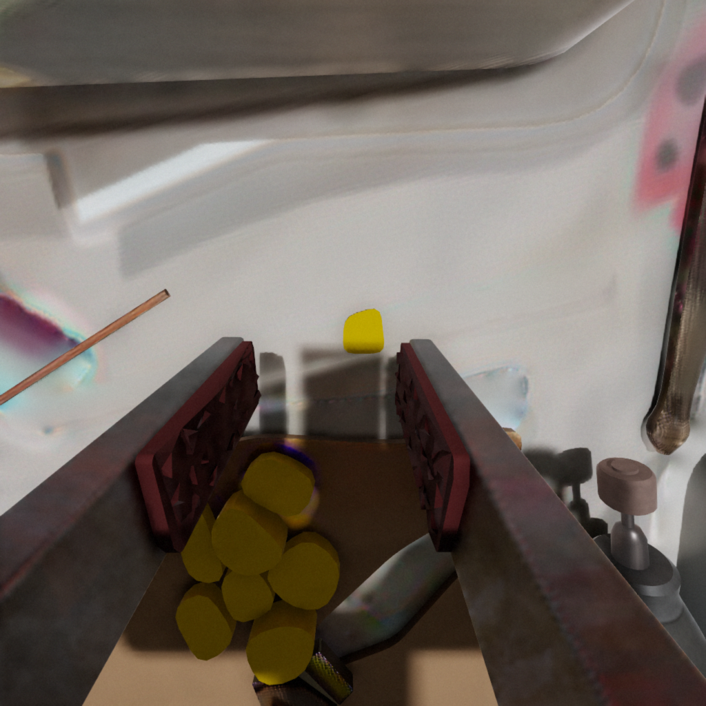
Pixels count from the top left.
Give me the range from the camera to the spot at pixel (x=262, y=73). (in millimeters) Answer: 85 millimeters, roughly.
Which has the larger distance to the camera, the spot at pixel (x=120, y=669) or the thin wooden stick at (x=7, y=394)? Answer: The spot at pixel (x=120, y=669) is the farther one.
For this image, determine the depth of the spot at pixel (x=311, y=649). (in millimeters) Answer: 110 millimeters or so.
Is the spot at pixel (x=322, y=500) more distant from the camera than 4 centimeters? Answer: Yes
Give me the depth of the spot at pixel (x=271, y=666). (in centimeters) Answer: About 11.1 centimeters from the camera.
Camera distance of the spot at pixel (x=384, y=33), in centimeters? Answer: Its depth is about 7.2 centimeters.
